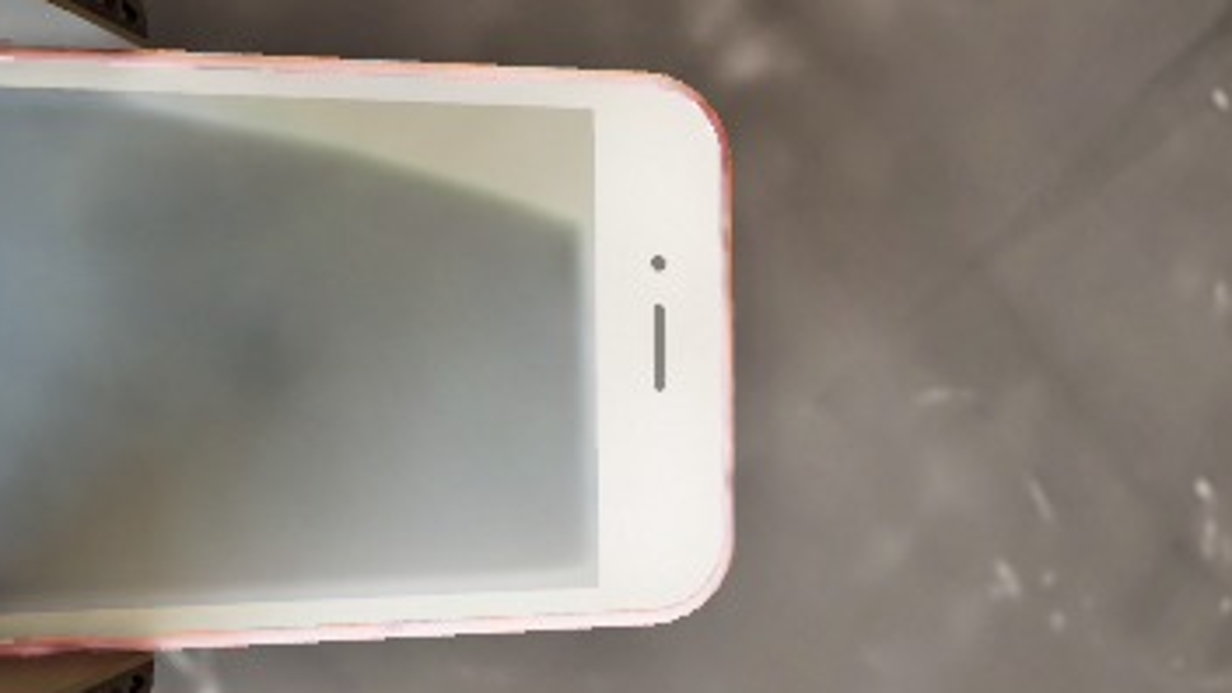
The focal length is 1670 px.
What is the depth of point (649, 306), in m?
0.208
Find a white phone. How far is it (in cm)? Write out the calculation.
Location: (15, 288)
Edge pixels: (87, 49), (87, 654)
Size in pixels = 654 - 49 = 605 px
Physical size: about 6.9 cm
Distance = focal length * physical size / size in pixels = 1670 * 6.9 / 605 = 19.0 cm
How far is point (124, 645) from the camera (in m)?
0.190
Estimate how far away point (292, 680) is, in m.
0.233
